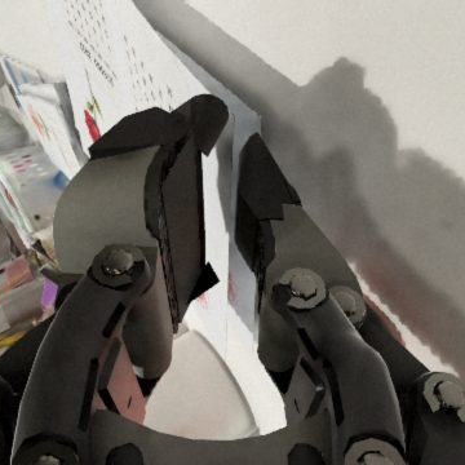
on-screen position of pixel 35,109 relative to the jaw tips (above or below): above
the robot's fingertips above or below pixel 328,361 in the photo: above
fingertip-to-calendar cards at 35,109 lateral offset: 7.0in left
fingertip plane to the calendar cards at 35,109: 9.7in
